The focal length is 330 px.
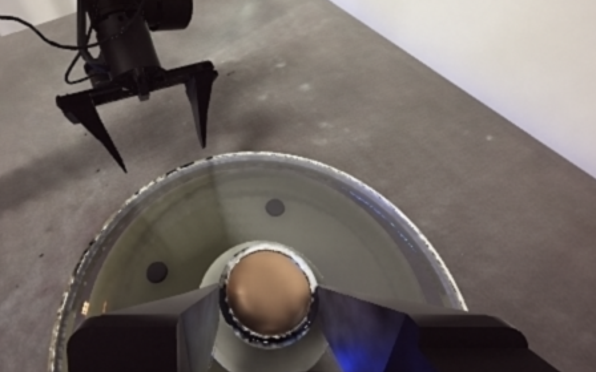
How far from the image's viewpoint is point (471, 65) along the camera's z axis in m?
0.55

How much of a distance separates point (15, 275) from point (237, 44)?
0.48 m

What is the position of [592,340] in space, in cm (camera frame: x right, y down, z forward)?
(26.8, 14.6, 39.8)

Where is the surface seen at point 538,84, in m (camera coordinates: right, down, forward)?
(0.293, -0.135, 0.504)

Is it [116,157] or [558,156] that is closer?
[116,157]

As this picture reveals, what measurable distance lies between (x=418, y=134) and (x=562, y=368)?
0.943 ft

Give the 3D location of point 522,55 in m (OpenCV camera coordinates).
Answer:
(0.273, -0.173, 0.498)

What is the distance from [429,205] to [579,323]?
16.9cm

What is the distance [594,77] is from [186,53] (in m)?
0.54

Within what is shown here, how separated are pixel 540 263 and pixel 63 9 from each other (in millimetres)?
1534

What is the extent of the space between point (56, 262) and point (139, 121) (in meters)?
0.22

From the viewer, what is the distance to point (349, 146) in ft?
1.58

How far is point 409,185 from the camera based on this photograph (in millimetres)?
464

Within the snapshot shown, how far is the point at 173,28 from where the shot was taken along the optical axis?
14.65 inches

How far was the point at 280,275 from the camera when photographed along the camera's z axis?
0.510ft

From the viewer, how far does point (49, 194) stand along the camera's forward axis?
37.0cm

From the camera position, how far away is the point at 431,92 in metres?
0.56

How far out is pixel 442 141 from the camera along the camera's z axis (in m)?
0.51

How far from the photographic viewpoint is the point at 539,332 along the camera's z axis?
1.288 ft
